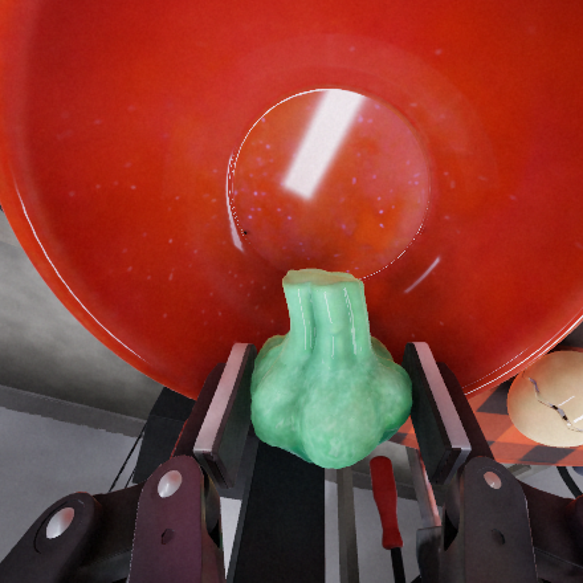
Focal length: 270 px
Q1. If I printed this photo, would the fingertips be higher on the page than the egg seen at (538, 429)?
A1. yes

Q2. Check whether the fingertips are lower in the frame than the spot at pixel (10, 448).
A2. no

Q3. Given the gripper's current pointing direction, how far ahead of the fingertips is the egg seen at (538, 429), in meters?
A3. 0.009m

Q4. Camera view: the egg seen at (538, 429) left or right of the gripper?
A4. right

